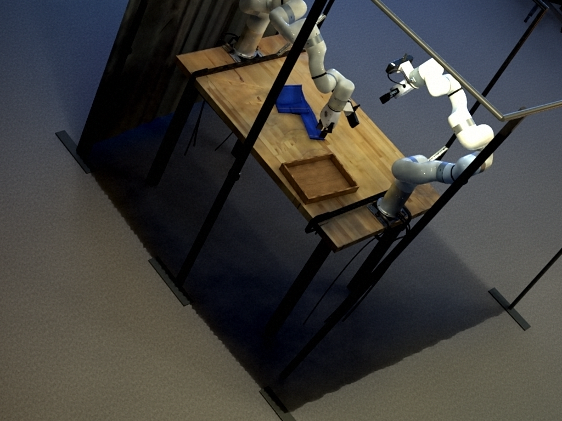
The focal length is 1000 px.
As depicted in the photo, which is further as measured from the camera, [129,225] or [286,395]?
[129,225]

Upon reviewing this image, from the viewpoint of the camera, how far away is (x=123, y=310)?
4588 millimetres

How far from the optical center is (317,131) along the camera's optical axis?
4696 millimetres

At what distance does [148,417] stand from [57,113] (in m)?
1.832

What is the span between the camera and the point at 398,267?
5513 millimetres

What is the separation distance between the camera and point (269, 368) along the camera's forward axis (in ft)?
15.402

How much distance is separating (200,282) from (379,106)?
2.161m

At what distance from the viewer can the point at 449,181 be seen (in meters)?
4.155

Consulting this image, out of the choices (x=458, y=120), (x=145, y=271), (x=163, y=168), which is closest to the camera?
(x=458, y=120)

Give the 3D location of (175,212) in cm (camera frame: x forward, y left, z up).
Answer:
(513.3, 53.9, -1.0)

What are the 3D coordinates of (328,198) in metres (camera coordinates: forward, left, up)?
(4.400, -0.209, 0.054)

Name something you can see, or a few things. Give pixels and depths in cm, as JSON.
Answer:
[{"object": "box", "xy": [315, 181], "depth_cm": 444.7}]

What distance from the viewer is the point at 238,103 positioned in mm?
4614

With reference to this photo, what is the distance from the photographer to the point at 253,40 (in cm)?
478.1

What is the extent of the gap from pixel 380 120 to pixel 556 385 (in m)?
2.005

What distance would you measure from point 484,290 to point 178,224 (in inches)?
71.41

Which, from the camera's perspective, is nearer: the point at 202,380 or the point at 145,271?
the point at 202,380

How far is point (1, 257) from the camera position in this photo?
4520 mm
